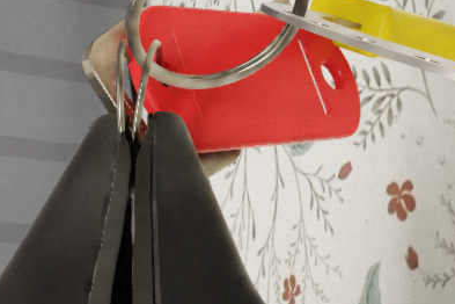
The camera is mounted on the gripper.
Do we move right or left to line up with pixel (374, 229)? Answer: right
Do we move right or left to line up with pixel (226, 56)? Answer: right
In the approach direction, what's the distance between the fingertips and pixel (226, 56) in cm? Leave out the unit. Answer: 2.3
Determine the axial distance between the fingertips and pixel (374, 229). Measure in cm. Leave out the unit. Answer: 14.3
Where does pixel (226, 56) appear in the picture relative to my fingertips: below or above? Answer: above
